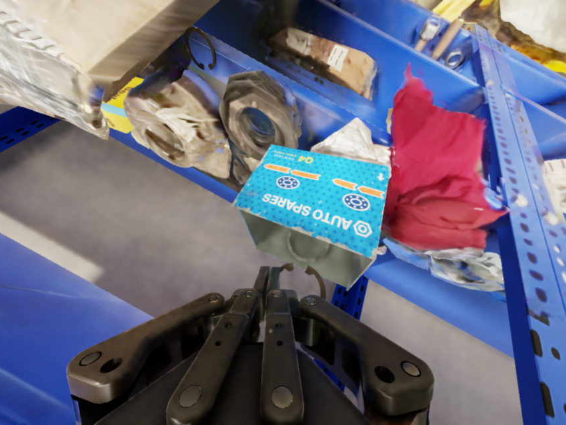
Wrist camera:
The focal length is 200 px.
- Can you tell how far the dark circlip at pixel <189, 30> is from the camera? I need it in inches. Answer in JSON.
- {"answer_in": 9.7}
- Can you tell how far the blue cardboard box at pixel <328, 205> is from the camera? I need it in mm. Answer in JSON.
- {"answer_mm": 201}
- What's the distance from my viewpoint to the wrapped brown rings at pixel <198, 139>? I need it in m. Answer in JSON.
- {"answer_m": 0.294}
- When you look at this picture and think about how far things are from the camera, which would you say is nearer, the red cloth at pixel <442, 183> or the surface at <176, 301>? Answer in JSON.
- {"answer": "red cloth at pixel <442, 183>"}
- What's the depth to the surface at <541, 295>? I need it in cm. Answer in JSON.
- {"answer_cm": 18.6}
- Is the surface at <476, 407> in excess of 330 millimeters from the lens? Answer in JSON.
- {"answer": true}
